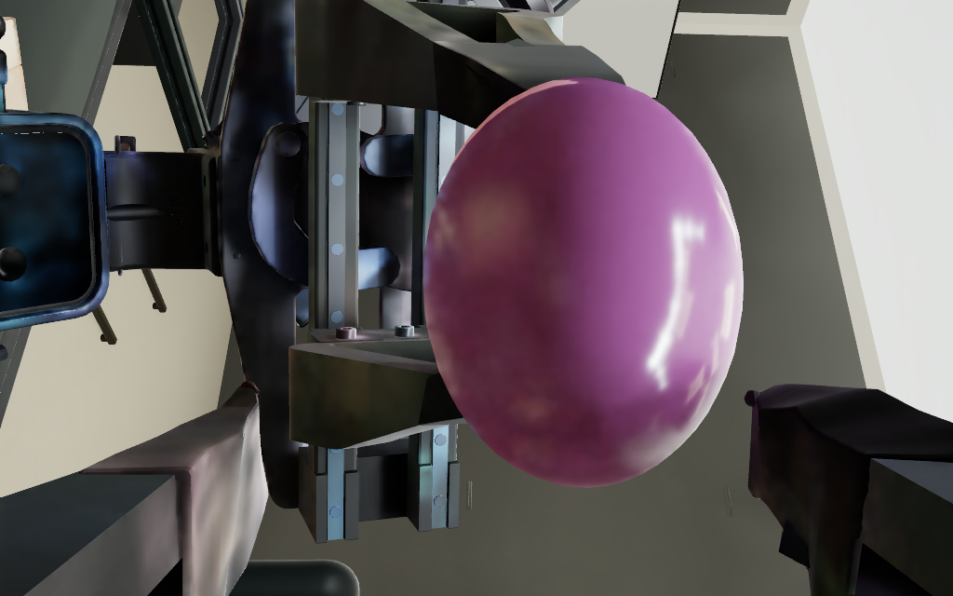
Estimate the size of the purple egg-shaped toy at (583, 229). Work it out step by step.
Physical size ≈ 5.2 cm
Edges: (583, 77), (583, 487)
Size in pixels = 487 - 77 = 410 px
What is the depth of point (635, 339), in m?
0.10
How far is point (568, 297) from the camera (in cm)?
10.5
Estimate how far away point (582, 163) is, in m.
0.11
